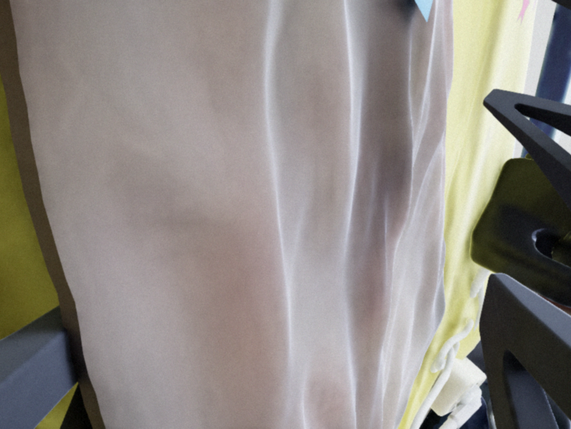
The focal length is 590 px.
### Camera distance of point (210,411), in cm? No need to be exact. Return JSON.
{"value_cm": 13}

### Compute the depth of the white cord at (436,365) in camera coordinates. Measure in cm. No need to be exact. Return JSON.
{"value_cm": 52}

### Out of point (528,385) and point (440,224), which is closer in? Return JSON.
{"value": "point (528,385)"}

### Which is the closer of the two, point (388,129) or point (480,173)? Return JSON.
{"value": "point (388,129)"}

### Is distance camera to point (466,299) smaller than 80 centimeters? Return JSON.
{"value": true}

